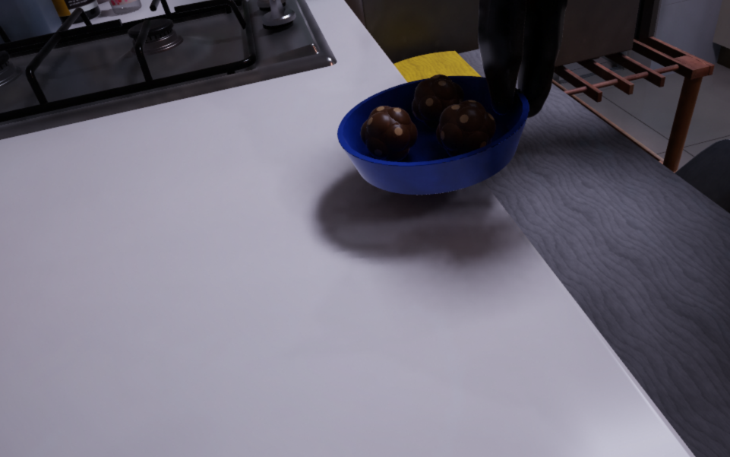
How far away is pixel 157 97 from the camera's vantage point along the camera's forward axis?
0.502 metres

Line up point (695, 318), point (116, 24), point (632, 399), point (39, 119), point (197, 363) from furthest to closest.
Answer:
point (116, 24), point (39, 119), point (695, 318), point (197, 363), point (632, 399)

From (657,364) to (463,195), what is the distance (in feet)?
0.502

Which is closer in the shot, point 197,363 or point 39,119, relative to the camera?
point 197,363

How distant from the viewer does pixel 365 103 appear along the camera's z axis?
334 millimetres

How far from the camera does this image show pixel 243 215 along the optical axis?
0.333 meters

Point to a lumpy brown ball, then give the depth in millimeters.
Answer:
(380, 127), 289 millimeters

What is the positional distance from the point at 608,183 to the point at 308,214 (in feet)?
0.939

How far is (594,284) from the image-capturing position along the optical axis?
1.242ft

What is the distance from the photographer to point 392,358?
229 millimetres

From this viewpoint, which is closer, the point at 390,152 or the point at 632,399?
the point at 632,399

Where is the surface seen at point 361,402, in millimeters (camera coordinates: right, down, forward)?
(-1, 68, 214)

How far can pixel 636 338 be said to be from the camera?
1.107 ft

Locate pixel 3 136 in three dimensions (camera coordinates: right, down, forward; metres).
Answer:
(-0.323, -0.082, 0.491)

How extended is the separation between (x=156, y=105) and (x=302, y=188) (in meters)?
0.232

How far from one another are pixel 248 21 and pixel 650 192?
1.503 feet

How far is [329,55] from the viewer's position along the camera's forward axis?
1.705 ft

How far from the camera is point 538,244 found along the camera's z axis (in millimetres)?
421
